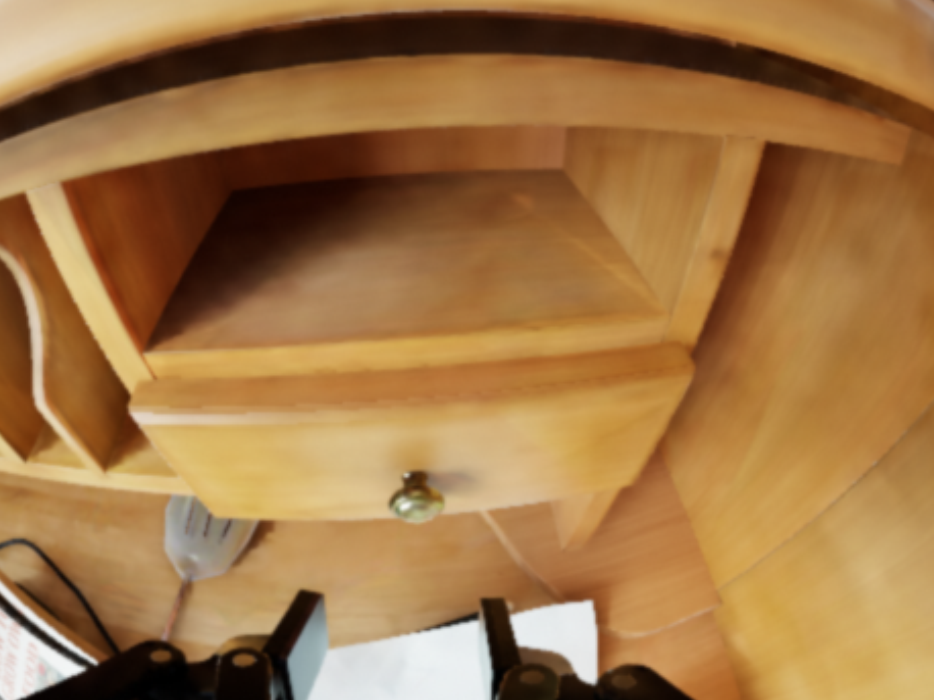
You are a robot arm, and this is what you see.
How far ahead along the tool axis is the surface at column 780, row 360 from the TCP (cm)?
approx. 9.1 cm

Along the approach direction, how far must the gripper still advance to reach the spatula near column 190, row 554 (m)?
approx. 0.190 m

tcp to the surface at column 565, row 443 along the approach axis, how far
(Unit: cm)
approx. 4.2 cm

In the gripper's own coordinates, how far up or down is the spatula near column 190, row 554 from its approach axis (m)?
down 0.085 m

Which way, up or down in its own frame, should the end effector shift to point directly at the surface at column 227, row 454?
up

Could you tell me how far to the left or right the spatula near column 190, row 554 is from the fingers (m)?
left 0.190 m

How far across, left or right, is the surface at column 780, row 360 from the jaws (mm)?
right 207 mm

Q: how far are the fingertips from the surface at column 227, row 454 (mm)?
approx. 86 mm

